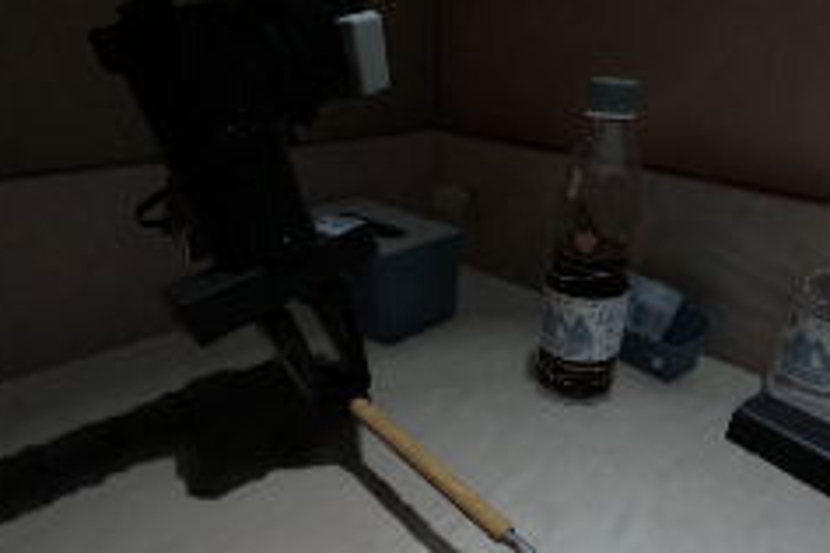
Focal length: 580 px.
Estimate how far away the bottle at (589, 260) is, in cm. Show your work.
Physical size ≈ 20.8 cm
Endpoints: (569, 401), (612, 112)
Apparent size = √((612 − 569)² + (401 − 112)²) = 292 px
Distance = focal length × physical size ÷ apparent size = 580 × 20.8 ÷ 292 = 41.3 cm
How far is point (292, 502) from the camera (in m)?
0.357
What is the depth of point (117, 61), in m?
0.253
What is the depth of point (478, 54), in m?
0.628
